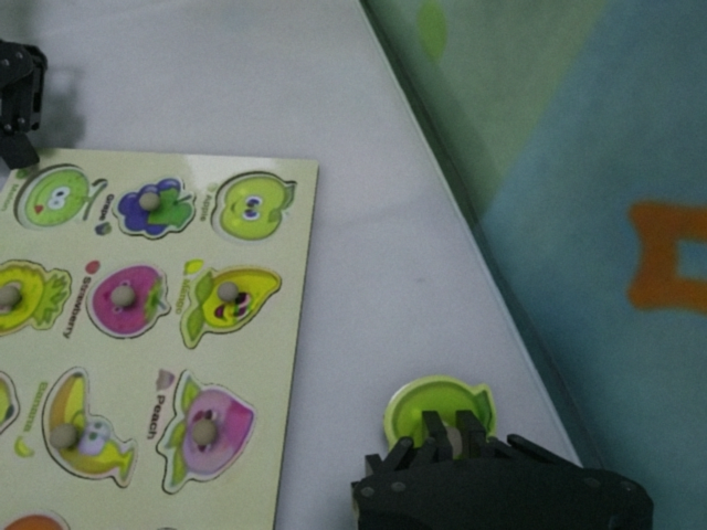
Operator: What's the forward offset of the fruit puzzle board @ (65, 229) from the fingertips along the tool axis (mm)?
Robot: 81 mm
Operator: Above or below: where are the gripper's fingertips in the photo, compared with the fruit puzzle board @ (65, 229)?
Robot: below
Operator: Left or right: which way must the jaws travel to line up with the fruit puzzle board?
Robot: left
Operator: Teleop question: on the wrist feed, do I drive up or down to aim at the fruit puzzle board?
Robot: up
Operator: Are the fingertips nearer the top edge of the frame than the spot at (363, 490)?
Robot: yes
